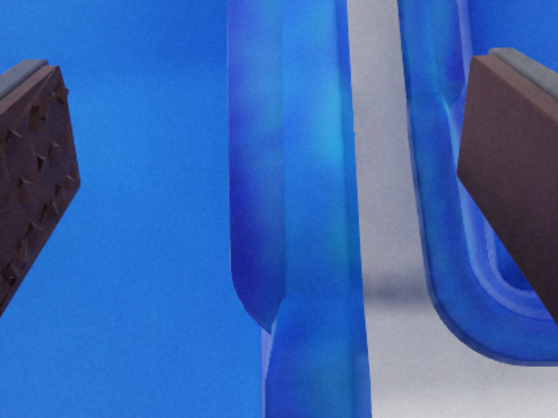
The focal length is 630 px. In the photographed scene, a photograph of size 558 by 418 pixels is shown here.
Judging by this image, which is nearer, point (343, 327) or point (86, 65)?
point (343, 327)

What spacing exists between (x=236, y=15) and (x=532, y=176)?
0.178ft

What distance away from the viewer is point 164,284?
16.7cm

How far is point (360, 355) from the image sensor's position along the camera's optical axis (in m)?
0.082

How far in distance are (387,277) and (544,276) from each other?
7.74 inches

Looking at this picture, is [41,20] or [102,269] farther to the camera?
[41,20]

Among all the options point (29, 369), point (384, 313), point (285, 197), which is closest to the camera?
point (285, 197)

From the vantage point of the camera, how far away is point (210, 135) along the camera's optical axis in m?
0.175

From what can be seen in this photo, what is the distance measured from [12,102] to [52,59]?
12.8 centimetres

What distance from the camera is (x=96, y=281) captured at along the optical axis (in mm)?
172

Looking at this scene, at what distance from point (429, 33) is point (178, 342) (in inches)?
5.07

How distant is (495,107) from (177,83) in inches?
4.56

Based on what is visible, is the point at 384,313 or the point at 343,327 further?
the point at 384,313

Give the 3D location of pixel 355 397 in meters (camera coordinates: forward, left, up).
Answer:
(0.075, -0.009, -0.023)

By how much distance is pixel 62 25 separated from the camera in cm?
19.6

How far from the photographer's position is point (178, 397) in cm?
15.8

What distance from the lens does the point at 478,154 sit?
0.091m

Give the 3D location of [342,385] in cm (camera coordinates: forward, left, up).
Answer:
(7.4, -0.7, -2.1)

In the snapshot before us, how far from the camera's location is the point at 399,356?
255 mm

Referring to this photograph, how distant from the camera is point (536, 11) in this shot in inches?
10.84

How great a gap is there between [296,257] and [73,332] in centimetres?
10.2

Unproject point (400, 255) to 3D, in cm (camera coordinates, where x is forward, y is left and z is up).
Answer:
(26.5, -5.1, -1.9)

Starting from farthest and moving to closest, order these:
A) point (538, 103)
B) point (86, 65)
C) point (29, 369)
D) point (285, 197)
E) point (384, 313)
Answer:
point (384, 313) > point (86, 65) > point (29, 369) > point (285, 197) > point (538, 103)
